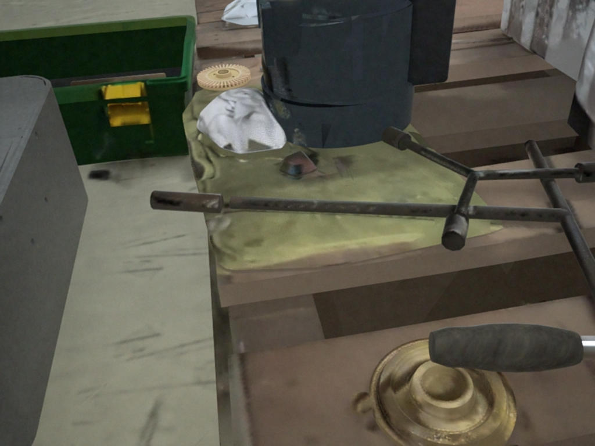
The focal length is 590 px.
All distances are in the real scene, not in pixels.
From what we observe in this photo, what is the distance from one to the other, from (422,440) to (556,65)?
0.496 metres

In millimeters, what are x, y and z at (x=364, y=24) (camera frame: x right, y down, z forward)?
(53, -158, 471)

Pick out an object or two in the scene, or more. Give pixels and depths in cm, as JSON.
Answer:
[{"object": "ratchet wrench", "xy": [498, 350], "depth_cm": 30.4}, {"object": "cream impeller", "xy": [240, 73], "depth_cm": 66.7}, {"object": "white rag", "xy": [231, 113], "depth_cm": 53.4}]

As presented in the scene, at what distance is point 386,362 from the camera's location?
0.335 meters

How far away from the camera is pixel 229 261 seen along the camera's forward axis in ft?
1.355

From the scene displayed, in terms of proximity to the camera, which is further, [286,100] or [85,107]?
[85,107]

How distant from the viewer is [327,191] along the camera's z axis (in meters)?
0.472

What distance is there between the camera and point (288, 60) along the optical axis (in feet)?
1.653

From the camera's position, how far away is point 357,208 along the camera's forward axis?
444mm

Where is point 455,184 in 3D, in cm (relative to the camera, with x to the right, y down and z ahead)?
(12.7, -3.1, 47.7)

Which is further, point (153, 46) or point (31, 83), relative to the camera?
point (153, 46)

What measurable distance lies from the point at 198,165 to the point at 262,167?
61 mm

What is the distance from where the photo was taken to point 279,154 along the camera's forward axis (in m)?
0.524

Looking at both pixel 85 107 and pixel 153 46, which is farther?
pixel 153 46

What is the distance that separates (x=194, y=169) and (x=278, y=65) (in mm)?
116

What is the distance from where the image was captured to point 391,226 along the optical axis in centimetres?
43.5

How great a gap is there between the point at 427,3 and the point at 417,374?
1.060ft

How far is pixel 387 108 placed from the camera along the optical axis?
0.520 metres
